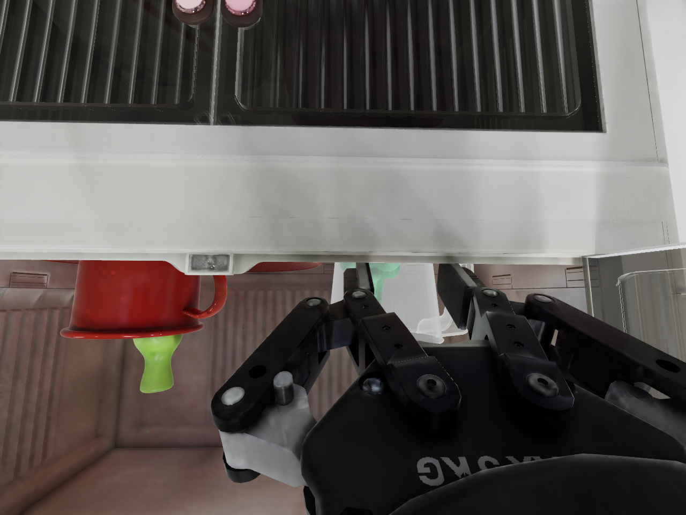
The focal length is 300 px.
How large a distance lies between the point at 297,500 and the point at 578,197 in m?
0.341

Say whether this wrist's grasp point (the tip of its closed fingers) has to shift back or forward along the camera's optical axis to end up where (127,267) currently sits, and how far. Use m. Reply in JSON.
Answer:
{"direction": "forward", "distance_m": 0.033}

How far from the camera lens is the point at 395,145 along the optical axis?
0.146m

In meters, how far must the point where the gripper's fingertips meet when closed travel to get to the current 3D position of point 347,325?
0.062

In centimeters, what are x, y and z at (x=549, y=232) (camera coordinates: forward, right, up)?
(14.2, 9.8, 1.2)

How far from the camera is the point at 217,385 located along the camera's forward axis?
0.406 m

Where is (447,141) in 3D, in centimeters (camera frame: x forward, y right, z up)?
(14.7, 5.1, 5.7)

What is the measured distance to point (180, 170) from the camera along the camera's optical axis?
0.141 meters

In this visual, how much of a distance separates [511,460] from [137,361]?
1.553ft

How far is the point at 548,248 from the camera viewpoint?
0.463ft

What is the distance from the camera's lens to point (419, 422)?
0.066m

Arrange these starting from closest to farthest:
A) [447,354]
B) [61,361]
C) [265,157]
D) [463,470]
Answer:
[463,470] < [447,354] < [265,157] < [61,361]

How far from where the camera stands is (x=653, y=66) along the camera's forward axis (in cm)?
15.6

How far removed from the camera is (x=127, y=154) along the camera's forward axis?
14.1 centimetres

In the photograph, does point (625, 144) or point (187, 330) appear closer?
point (625, 144)

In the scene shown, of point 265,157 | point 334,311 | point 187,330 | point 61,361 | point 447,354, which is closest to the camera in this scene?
point 447,354

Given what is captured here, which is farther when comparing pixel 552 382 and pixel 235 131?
pixel 235 131

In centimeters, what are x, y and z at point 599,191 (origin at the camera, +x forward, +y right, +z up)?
(14.5, 12.4, 3.2)

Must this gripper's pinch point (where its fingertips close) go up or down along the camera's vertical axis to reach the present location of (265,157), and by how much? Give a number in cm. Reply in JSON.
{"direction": "up", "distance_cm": 5.8}

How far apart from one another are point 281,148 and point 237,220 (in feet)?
0.133

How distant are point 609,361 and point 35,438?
0.453 meters

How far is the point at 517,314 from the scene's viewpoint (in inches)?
4.62

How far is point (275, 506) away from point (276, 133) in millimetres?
327

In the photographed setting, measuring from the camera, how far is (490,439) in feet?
0.216

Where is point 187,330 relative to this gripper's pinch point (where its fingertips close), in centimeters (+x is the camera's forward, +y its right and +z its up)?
(5.3, -14.9, -4.4)

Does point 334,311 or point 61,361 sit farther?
point 61,361

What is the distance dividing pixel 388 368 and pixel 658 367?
76 mm
